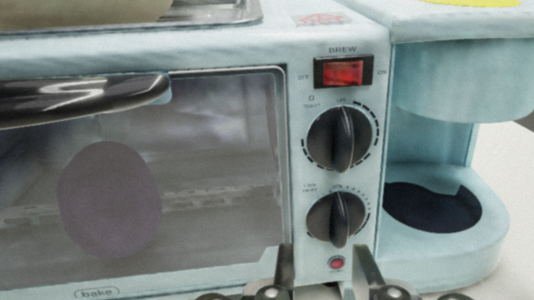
> 2.2 inches forward along the gripper axis — would that still leave it short of the spot at pixel (504, 53)? Answer yes or no.
no
> Relative to the gripper's current aim, how far over and up or down is the grey metal tray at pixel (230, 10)? Answer in inches.
2.7 inches to the left / 5.7 inches up
> move needed by the fingertips to reach the spot at pixel (460, 279), gripper frame
Answer in inches.
4.3 inches to the right / 2.4 inches down / 3.5 inches forward
> How far should the fingers shift up or down, in the wrist frame, to be in line with the spot at pixel (504, 53)? Answer in inches.
3.9 inches up
> Side offset from my fingertips to the spot at pixel (504, 53)? Answer in inches.
4.0 inches to the right
> How far ahead of your fingertips is the grey metal tray, counting only the way the gripper faces? Answer in inches.
6.0 inches
